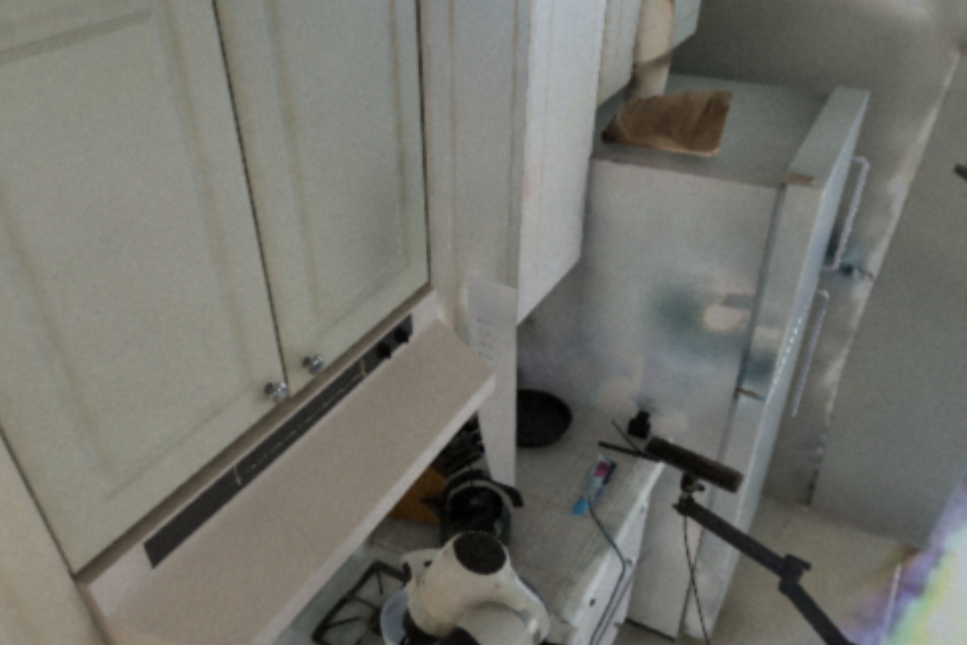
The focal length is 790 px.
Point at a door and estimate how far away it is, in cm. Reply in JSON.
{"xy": [333, 65], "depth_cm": 99.0}
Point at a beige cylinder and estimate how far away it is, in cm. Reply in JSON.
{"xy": [653, 79], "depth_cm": 192.0}
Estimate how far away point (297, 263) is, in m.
1.05
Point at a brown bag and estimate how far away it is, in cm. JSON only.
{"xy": [653, 127], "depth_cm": 181.4}
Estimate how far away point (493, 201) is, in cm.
150.3
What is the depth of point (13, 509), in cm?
78.8
